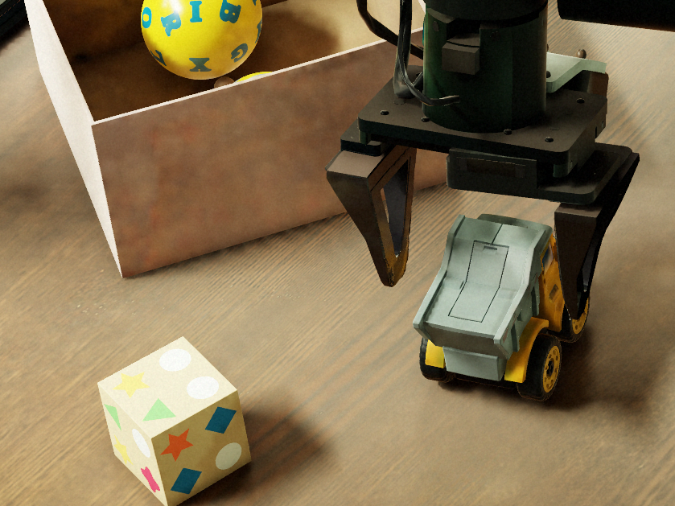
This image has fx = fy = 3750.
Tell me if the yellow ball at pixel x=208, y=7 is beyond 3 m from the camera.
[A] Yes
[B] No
B
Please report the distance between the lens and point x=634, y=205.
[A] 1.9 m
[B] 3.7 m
A
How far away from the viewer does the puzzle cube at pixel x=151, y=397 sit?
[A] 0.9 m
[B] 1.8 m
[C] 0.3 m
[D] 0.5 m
B
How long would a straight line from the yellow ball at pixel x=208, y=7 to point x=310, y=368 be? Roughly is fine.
0.2 m.
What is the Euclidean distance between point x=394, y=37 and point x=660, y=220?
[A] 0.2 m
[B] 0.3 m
A
